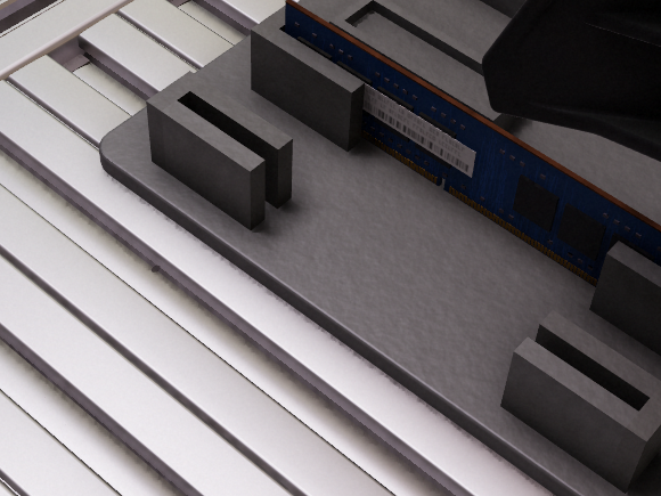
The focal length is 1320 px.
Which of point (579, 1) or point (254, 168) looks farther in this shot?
point (254, 168)

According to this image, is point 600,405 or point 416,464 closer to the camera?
point 600,405

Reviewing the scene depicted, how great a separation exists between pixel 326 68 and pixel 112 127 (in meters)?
0.063

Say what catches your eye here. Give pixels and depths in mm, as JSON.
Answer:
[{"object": "ram stick", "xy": [593, 225], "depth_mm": 306}]

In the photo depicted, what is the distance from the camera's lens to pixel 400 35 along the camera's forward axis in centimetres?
36.8

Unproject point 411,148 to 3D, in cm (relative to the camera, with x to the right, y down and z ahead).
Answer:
(2.1, -2.6, 33.8)

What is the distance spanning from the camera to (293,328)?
31.8cm

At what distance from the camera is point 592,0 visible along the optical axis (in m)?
0.236

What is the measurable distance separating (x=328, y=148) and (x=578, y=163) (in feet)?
0.219

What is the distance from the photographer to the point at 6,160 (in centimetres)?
36.1

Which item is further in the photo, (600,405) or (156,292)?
(156,292)

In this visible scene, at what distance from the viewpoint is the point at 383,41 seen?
14.43 inches

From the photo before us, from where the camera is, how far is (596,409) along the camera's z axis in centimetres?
27.3

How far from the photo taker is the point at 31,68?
1.219 ft

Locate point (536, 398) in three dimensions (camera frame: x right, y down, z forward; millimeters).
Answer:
(45, 33, 286)

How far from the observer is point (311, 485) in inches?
11.45

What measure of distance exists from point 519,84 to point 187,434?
0.109m

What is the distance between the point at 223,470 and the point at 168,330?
41mm
